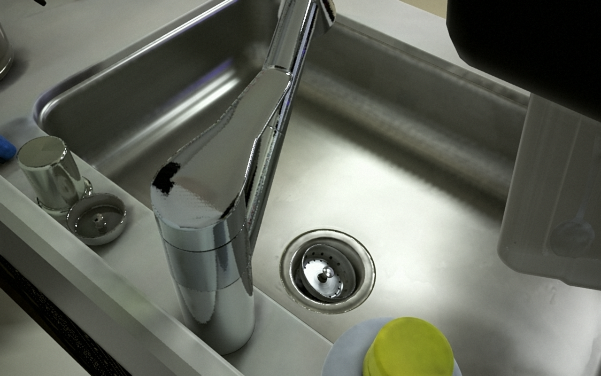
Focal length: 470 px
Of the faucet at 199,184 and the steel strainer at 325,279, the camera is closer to the faucet.
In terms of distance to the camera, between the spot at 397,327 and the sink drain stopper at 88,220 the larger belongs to the sink drain stopper at 88,220.
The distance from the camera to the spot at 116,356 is 352 mm.
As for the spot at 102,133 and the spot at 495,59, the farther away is the spot at 102,133.
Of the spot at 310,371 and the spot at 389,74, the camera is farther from the spot at 389,74.
